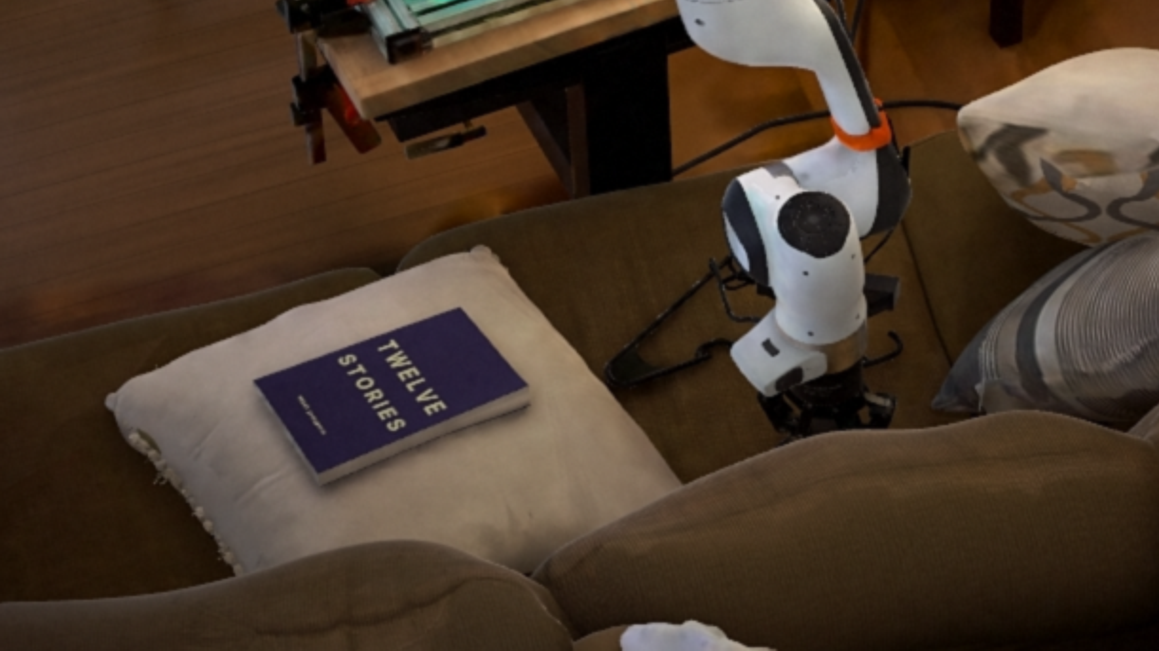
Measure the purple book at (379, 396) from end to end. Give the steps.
Real size ≈ 23.0 cm
Opposite edges: (284, 434), (498, 351)
Apparent size = √((498 − 284)² + (434 − 351)²) = 230 px
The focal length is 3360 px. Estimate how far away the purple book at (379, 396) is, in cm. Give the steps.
Depth = focal length × real size ÷ apparent size = 3360 × 23.0 ÷ 230 = 336.0 cm
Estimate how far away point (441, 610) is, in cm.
279.0
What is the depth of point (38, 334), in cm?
423.2
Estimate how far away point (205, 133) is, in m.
4.49
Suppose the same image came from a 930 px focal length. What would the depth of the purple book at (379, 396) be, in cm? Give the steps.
Depth = focal length × real size ÷ apparent size = 930 × 23.0 ÷ 230 = 93.0 cm
